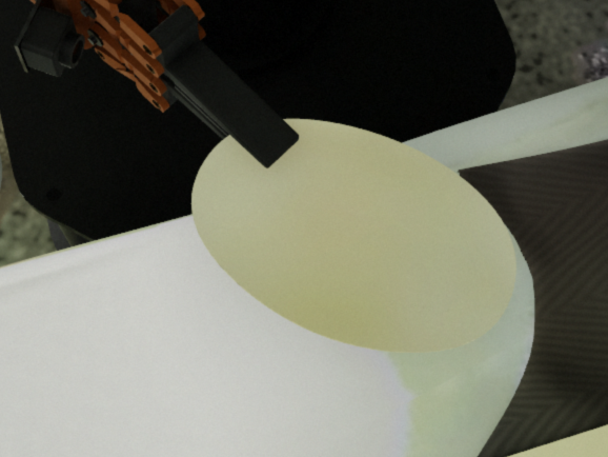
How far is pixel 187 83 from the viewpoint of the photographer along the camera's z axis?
0.506 meters

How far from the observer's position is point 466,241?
1.646ft

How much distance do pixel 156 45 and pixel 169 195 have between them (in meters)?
0.461

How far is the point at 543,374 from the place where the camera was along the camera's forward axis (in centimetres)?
53.4

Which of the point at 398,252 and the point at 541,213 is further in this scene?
the point at 541,213

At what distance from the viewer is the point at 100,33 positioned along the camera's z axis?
53.5cm

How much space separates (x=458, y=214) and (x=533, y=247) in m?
0.073

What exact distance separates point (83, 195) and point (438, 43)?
350mm

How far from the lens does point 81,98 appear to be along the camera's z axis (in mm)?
982

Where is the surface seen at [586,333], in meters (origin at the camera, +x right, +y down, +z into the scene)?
(0.141, 0.052, 0.542)

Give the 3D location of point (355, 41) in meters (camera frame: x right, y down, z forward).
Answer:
(0.047, -0.173, 1.000)

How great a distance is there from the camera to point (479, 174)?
57.5cm

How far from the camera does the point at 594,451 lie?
0.517 m

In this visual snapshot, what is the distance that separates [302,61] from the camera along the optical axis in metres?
0.993

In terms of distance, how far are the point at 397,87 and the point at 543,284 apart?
458 millimetres

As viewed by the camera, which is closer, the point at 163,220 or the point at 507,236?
the point at 507,236

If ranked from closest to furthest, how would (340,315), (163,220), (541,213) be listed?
(340,315) → (541,213) → (163,220)
